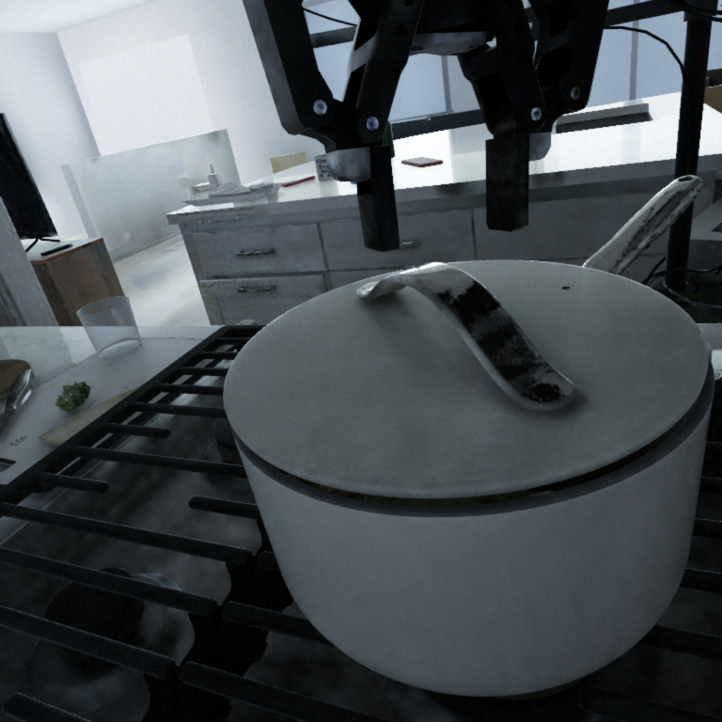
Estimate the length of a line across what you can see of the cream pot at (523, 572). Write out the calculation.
Physical size ≈ 15.3 cm
Opposite edges: (281, 573), (695, 512)
Apparent size = √((695 − 281)² + (573 − 512)²) = 418 px
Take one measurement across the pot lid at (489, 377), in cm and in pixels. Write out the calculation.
Physical size ≈ 18.5 cm
Opposite edges: (223, 389), (707, 369)
Apparent size = √((707 − 223)² + (389 − 369)²) = 484 px
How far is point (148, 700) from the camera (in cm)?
31.5
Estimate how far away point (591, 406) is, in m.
0.181
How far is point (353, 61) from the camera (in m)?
0.204
